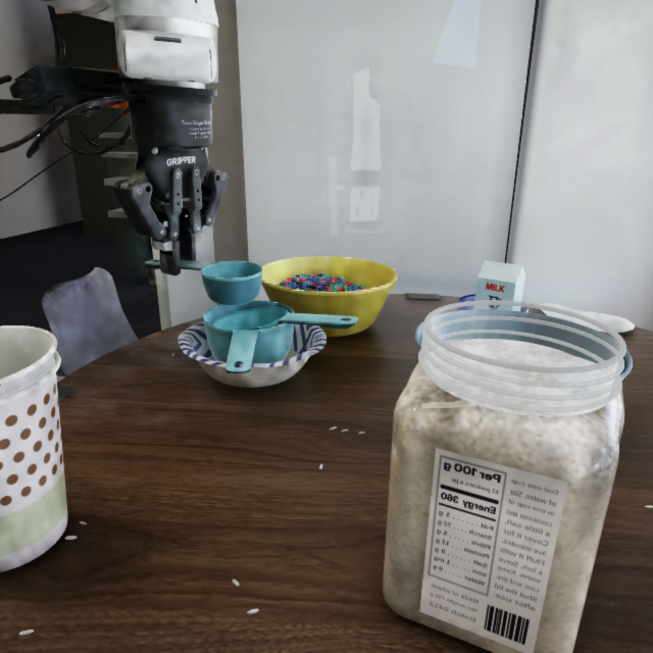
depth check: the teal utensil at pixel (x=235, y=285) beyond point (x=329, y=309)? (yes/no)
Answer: No.
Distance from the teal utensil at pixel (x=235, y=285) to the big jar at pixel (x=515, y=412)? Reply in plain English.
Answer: Straight-line distance, the big jar at pixel (x=515, y=412) to the teal utensil at pixel (x=235, y=285): 33.8 cm.
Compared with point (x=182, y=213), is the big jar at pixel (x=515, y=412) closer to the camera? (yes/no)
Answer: Yes.
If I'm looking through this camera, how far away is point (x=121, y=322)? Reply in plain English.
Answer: The image puts point (x=121, y=322) at a depth of 207.0 cm.
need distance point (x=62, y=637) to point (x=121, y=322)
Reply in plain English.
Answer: The distance of point (x=62, y=637) from point (x=121, y=322) is about 192.9 cm.
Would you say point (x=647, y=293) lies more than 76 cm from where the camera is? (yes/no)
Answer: Yes.
